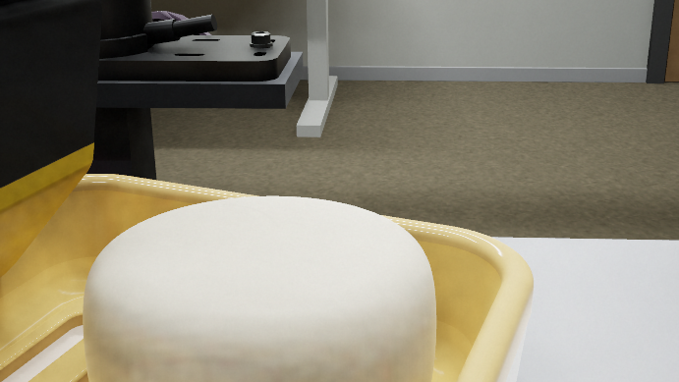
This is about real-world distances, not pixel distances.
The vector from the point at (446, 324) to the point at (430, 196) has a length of 1.841 m.
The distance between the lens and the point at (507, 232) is 1.819 m.
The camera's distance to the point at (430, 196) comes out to 2.023 m.
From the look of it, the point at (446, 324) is 0.192 m from the camera.
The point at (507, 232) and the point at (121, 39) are 1.484 m apart.
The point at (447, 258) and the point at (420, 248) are 0.030 m apart.
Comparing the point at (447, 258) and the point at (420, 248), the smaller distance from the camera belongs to the point at (420, 248).
